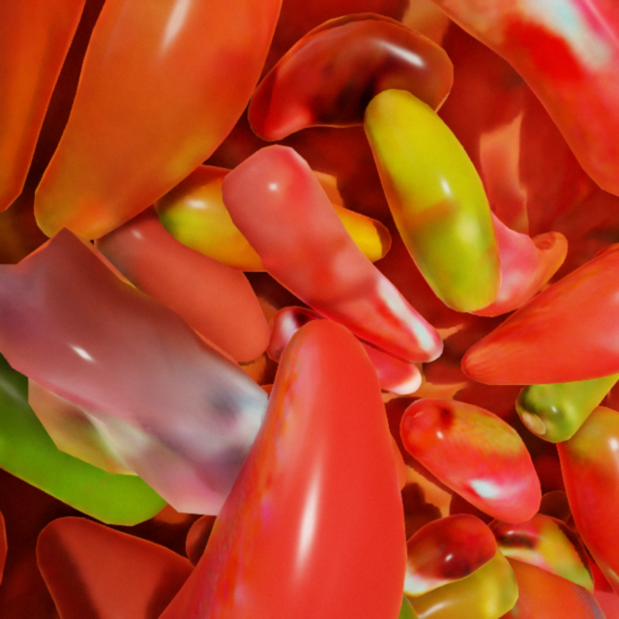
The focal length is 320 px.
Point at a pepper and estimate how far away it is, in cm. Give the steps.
Position in the image: (460, 448)
Endpoints: (409, 405), (540, 500)
Apparent size = √((540 − 409)² + (500 − 405)²) = 162 px
Actual size ≈ 5.9 cm
Depth = focal length × actual size ÷ apparent size = 320 × 5.9 ÷ 162 = 11.7 cm
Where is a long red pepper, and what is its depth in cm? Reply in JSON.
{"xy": [310, 450], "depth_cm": 4.7}
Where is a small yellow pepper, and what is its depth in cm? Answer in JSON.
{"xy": [209, 221], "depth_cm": 8.1}
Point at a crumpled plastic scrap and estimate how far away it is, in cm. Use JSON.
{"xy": [158, 400], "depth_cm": 4.9}
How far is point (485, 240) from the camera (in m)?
0.084
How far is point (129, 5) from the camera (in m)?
0.055
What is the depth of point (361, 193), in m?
0.119
